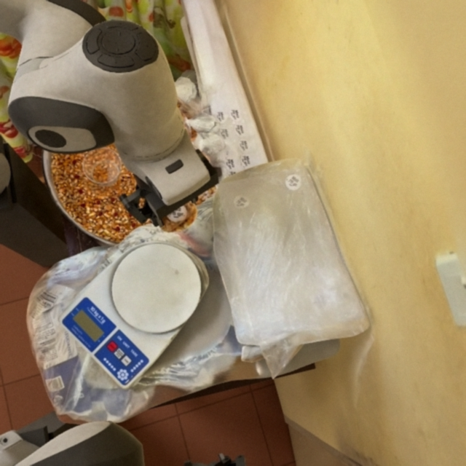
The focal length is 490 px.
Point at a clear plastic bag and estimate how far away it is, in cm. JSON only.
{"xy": [286, 266], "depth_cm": 79.7}
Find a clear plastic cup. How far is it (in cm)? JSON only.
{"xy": [94, 160], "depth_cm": 102.5}
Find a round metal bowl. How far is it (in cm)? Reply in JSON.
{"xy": [46, 166], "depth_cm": 97.8}
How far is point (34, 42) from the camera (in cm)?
52.5
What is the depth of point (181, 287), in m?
0.79
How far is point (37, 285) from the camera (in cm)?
89.6
